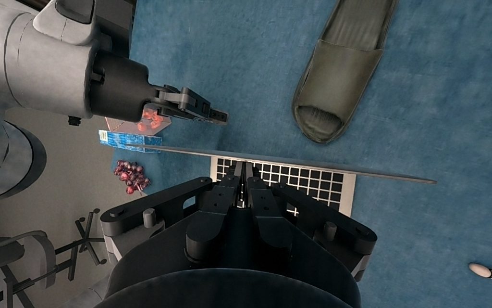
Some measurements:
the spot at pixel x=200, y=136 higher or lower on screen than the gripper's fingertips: Higher.
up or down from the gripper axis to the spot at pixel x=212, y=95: Up.
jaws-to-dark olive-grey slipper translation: Right: 14 centimetres, up: 13 centimetres and forward: 12 centimetres.
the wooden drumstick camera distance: 23 centimetres.
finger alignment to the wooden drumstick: Right: 33 centimetres and down: 16 centimetres.
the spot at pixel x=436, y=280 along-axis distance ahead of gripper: 5 centimetres.
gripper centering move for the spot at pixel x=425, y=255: Right: 29 centimetres and down: 17 centimetres.
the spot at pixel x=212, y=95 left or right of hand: Left.
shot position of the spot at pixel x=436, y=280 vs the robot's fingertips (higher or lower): Lower.
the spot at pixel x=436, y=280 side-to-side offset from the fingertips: Right: 30 centimetres.
